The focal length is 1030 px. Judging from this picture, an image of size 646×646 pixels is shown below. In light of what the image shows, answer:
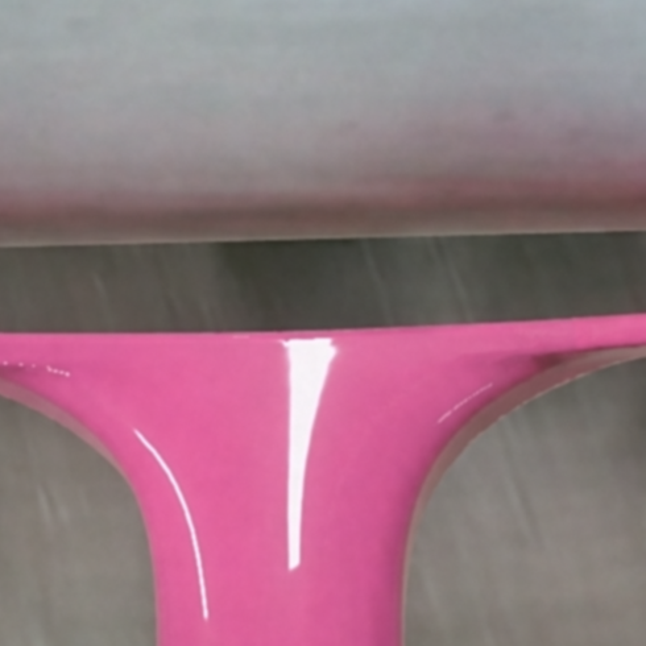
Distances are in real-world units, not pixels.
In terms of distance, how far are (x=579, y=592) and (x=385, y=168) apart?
0.084 m

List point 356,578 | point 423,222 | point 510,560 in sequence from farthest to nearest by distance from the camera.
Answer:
point 510,560
point 423,222
point 356,578

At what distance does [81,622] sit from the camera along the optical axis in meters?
0.156

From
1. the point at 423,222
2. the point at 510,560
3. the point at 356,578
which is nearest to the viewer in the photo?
the point at 356,578

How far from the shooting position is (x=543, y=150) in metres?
0.098

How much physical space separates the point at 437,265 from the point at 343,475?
0.281 feet

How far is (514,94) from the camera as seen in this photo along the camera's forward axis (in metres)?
0.094

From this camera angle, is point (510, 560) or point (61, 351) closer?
point (61, 351)

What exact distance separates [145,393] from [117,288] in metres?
0.083

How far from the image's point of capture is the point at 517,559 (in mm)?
155

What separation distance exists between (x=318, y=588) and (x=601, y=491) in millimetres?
87

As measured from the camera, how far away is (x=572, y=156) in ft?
0.322

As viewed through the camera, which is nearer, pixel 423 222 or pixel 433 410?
pixel 433 410

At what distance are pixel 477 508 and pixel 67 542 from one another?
6.3cm

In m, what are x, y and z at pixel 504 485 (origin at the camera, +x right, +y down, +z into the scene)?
(0.028, 0.025, 0.157)

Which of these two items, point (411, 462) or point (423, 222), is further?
point (423, 222)

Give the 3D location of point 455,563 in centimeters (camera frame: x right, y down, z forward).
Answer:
(2.0, 3.6, 15.5)

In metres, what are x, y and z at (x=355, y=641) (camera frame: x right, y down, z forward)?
(0.003, 0.025, 0.080)

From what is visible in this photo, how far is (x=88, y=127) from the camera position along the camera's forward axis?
97mm

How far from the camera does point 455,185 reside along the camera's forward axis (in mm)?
101

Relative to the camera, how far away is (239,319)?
0.539 ft

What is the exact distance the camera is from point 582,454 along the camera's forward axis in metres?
0.157
